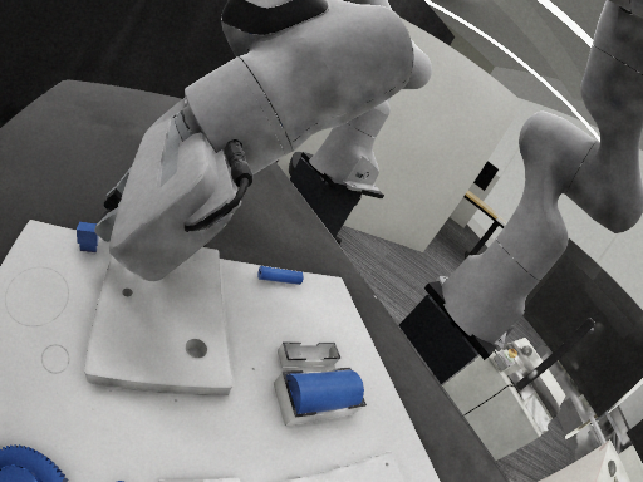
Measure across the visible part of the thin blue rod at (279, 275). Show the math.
Real size ≈ 5.2 cm
Edges: (257, 272), (303, 279)
Apparent size = √((303 - 257)² + (279 - 272)²) = 47 px
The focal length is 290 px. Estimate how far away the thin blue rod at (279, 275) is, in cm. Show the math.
Distance from the camera = focal length · real size / apparent size = 290 · 5.2 / 47 = 32.1 cm
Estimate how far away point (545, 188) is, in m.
0.331
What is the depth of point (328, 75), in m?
0.165
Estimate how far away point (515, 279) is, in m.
0.370
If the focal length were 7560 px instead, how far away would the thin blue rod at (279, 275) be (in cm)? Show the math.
Distance from the camera = focal length · real size / apparent size = 7560 · 5.2 / 47 = 836.4 cm
